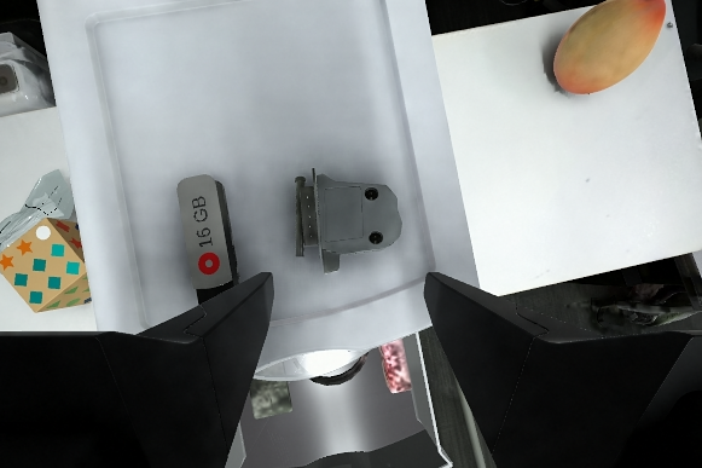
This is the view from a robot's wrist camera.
TCP lateral offset to the grey plug (inches; use signs: + is left) ... -0.1
hand-cam up/down offset from the gripper axis to the flash disk (inches; count down as positive) ... -0.6
the flash disk depth along approach from the gripper tips (inches) ... 0.8
pixel column 522, row 119 lateral position vs fingertips (inches; use signs: + is left) ... -8.2
gripper move toward the pink block (inches; use signs: + is left and down and forward) ... (-1.9, +4.5, +2.9)
